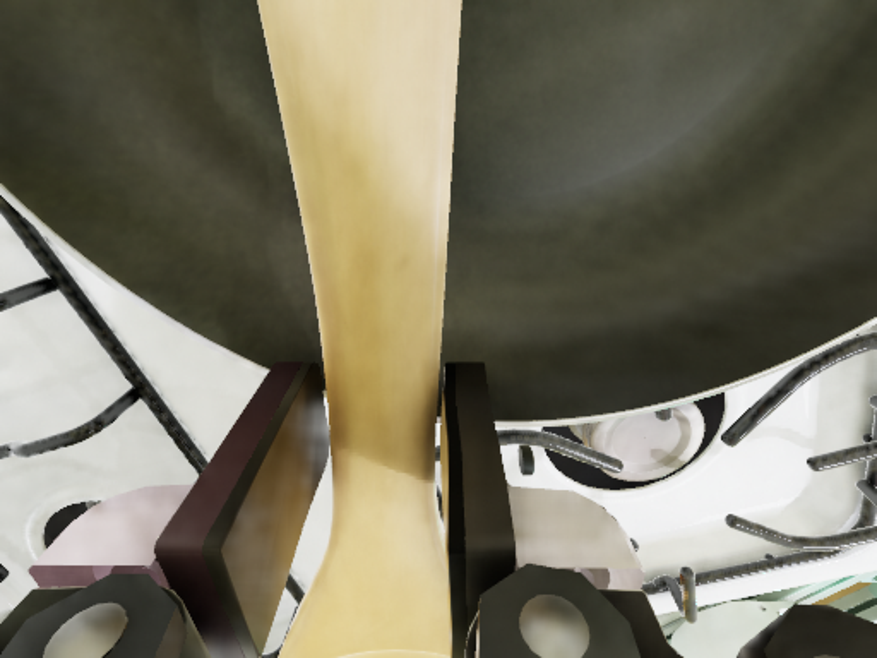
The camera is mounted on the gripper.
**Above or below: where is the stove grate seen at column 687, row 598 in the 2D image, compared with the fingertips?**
Below.

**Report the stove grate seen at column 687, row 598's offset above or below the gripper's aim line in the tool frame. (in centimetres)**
18.1 centimetres down.

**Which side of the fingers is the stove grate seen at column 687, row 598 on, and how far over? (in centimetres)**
14.1 centimetres to the right.

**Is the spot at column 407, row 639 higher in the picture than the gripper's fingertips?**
No.

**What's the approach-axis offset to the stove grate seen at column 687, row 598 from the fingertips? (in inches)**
2.8 inches.

